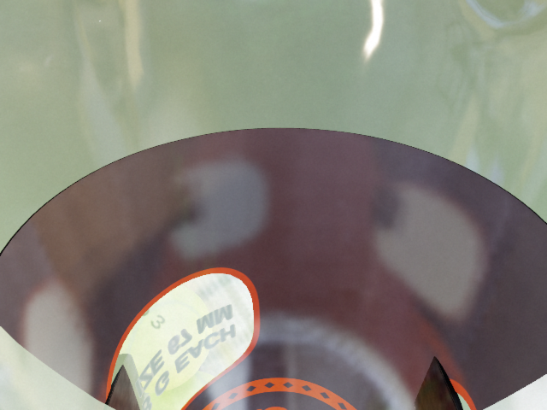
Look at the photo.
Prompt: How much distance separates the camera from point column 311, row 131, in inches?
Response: Approx. 3.3 inches.

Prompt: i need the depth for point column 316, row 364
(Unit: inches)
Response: Approx. 5.0 inches.

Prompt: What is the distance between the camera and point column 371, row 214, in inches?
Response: Approx. 3.5 inches.

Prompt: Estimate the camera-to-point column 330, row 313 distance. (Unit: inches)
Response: Approx. 4.4 inches.

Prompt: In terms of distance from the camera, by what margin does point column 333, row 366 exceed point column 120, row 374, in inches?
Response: Approx. 1.7 inches.

